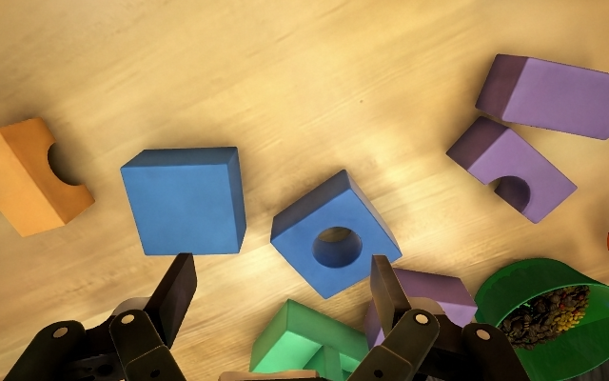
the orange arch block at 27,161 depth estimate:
22.1 cm.
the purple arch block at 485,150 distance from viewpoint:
21.7 cm.
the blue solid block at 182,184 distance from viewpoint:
22.5 cm.
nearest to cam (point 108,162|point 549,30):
Point 549,30.
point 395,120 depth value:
24.6 cm.
